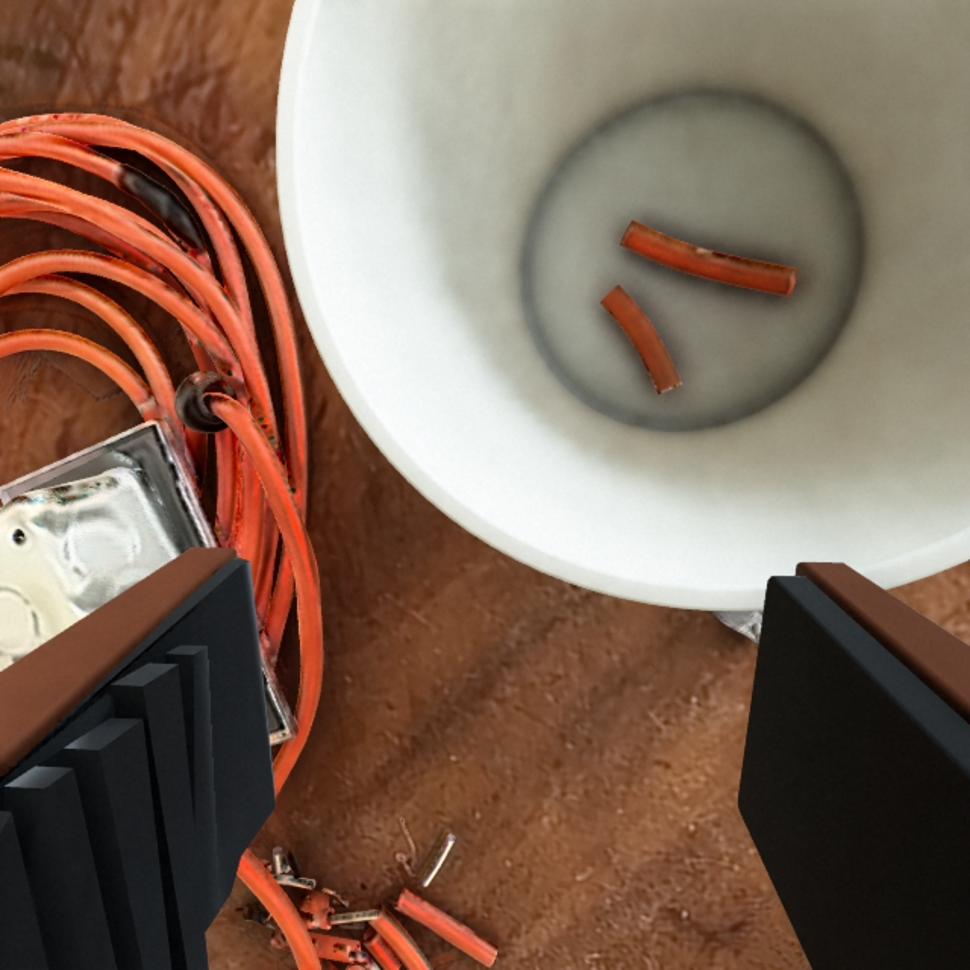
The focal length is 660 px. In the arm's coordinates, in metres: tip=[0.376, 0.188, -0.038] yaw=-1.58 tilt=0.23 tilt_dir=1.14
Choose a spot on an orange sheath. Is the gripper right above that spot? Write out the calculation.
Orange sheath: pixel (406, 905)
Going straight down, the gripper lands at: (565, 563)
Error right in the image ≈ -0.069 m
Error up in the image ≈ -0.179 m
Image right, in the arm's axes = (cos(yaw), sin(yaw)) = (cos(-1.58), sin(-1.58)) = (-0.009, -1.000)
Image up, in the arm's axes = (-sin(yaw), cos(yaw)) = (1.000, -0.009)
Move = error right × image right + error up × image up = -0.069 × (-0.009, -1.000) + (-0.179) × (1.000, -0.009) = (-0.178, 0.071) m
New position = tip + move = (0.376, 0.188) + (-0.178, 0.071) = (0.198, 0.259) m
Length of the move = √((-0.178)² + 0.071²) = 0.192 m
Lined up (within 0.02 m)? 0.192 ≥ 0.02, so no
